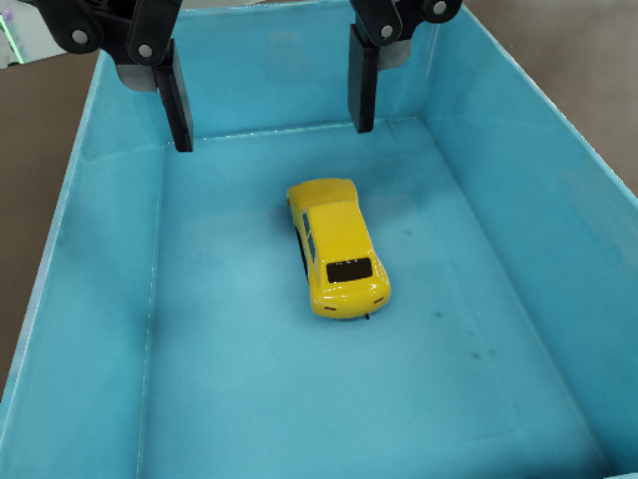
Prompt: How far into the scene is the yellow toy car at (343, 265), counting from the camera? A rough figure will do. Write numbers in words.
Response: twenty-six centimetres

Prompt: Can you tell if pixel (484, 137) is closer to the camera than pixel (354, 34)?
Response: no

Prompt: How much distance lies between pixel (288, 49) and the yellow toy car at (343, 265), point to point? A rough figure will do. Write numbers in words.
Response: eighteen centimetres

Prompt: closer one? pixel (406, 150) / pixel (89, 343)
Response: pixel (89, 343)

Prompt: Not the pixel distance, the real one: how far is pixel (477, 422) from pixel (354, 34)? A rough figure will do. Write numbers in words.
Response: nineteen centimetres

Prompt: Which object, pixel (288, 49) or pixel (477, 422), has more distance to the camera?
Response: pixel (288, 49)

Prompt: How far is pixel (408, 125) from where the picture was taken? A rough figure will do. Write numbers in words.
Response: forty centimetres

